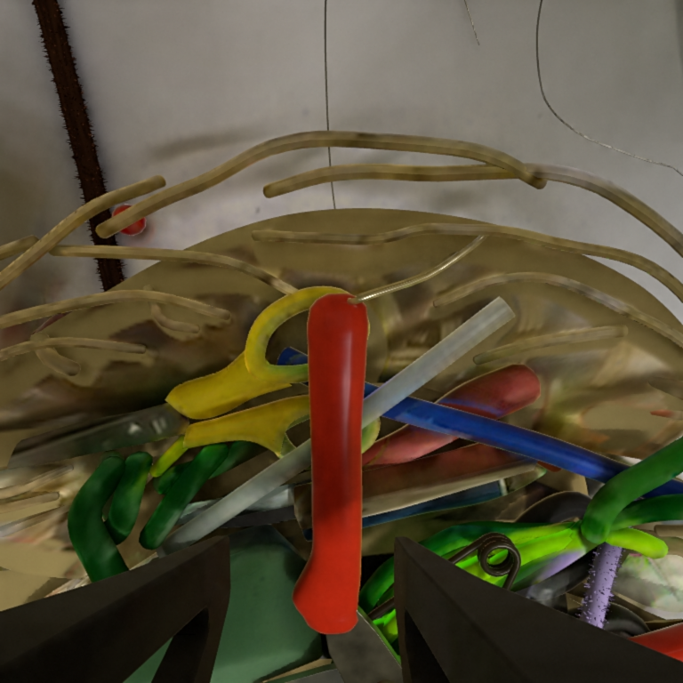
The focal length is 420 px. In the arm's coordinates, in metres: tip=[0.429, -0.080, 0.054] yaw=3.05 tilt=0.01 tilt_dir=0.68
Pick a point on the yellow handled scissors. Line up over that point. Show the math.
Yellow handled scissors: pixel (194, 401)
Spot straight below the gripper: (319, 504)
Offset right in the picture ≈ -0.039 m
Offset up in the picture ≈ 0.025 m
Picture right, in the arm's axes = (cos(yaw), sin(yaw)) = (cos(3.05), sin(3.05)) = (-0.996, 0.091)
Picture up, in the arm's axes = (-sin(yaw), cos(yaw)) = (-0.091, -0.996)
Move = offset right * picture right + offset up * picture up = -0.039 * (-0.996, 0.091) + 0.025 * (-0.091, -0.996) = (0.037, -0.028) m
New position = tip + move = (0.429, -0.080) + (0.037, -0.028) = (0.466, -0.108) m
Distance to move = sqrt(0.037^2 + (-0.028)^2) = 0.046 m
Already lined up (within 0.02 m)? 0.046 >= 0.02, so no
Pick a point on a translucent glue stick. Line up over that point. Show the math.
Translucent glue stick: pixel (494, 321)
Spot straight below the gripper: (319, 504)
Offset right in the picture ≈ 0.049 m
Offset up in the picture ≈ 0.051 m
Picture right, in the arm's axes = (cos(yaw), sin(yaw)) = (cos(3.05), sin(3.05)) = (-0.996, 0.091)
Picture up, in the arm's axes = (-sin(yaw), cos(yaw)) = (-0.091, -0.996)
Move = offset right * picture right + offset up * picture up = 0.049 * (-0.996, 0.091) + 0.051 * (-0.091, -0.996) = (-0.053, -0.046) m
New position = tip + move = (0.429, -0.080) + (-0.053, -0.046) = (0.376, -0.126) m
Distance to move = sqrt((-0.053)^2 + (-0.046)^2) = 0.070 m
Already lined up (within 0.02 m)? 0.070 >= 0.02, so no
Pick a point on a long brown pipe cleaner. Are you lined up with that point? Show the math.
Long brown pipe cleaner: pixel (72, 116)
Spot straight below the gripper: (319, 504)
Offset right in the picture ≈ -0.090 m
Offset up in the picture ≈ 0.121 m
Picture right, in the arm's axes = (cos(yaw), sin(yaw)) = (cos(3.05), sin(3.05)) = (-0.996, 0.091)
Picture up, in the arm's axes = (-sin(yaw), cos(yaw)) = (-0.091, -0.996)
Move = offset right * picture right + offset up * picture up = -0.090 * (-0.996, 0.091) + 0.121 * (-0.091, -0.996) = (0.079, -0.129) m
New position = tip + move = (0.429, -0.080) + (0.079, -0.129) = (0.508, -0.209) m
Distance to move = sqrt(0.079^2 + (-0.129)^2) = 0.151 m
Lined up (within 0.02 m)? 0.151 >= 0.02, so no
